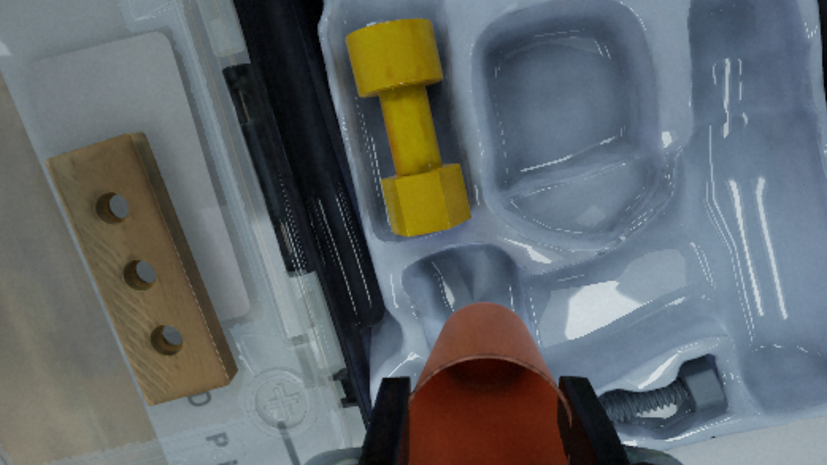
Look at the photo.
<question>How long is the brown wooden block, measured along its longest visible side? Use meters. Digits only.</question>
<answer>0.113</answer>
<question>Before I pick it up, is the brown wooden block wider than 0.02m? Write 1 for yes and 0 for no.</question>
<answer>1</answer>
<question>Find the depth of the grey toy bolt. Use meters. Digits only.</question>
<answer>0.197</answer>
